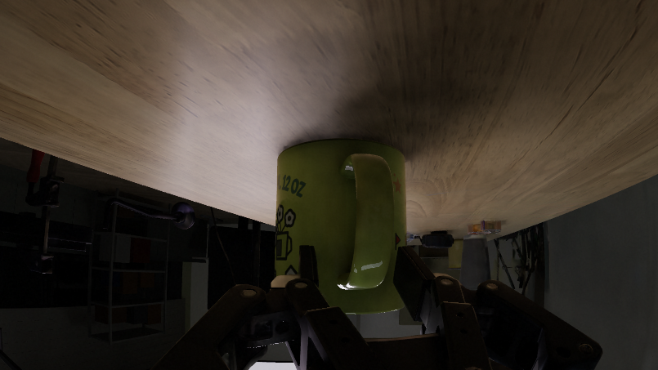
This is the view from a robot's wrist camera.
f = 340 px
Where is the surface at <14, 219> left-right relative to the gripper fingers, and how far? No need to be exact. Should be 15 in left.
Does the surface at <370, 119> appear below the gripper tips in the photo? No.
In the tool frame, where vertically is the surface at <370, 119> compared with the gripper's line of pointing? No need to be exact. Move 3 in up.
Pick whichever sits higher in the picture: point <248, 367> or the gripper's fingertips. The gripper's fingertips are higher in the picture.
